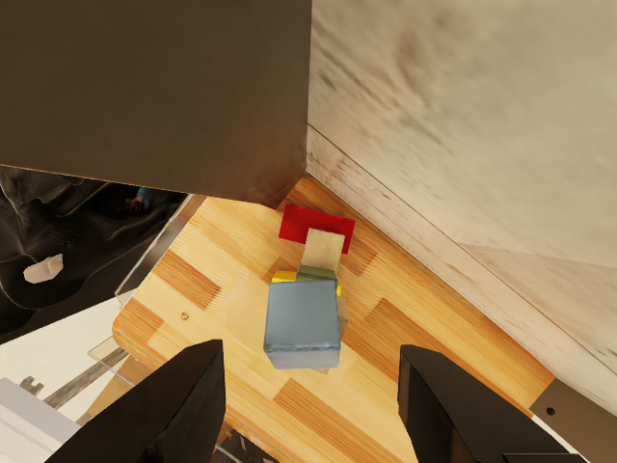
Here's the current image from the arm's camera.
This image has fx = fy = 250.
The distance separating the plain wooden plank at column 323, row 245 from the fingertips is 11.8 centimetres.
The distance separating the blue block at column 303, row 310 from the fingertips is 2.6 centimetres.
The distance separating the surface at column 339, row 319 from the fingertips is 3.5 centimetres.
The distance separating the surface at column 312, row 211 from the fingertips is 13.9 centimetres.
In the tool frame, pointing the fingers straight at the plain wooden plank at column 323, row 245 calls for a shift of 1.0 centimetres to the right and 1.6 centimetres up.
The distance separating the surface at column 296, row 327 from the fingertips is 2.0 centimetres.
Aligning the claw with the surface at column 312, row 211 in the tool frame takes 0.2 centimetres to the right and 4.1 centimetres up.
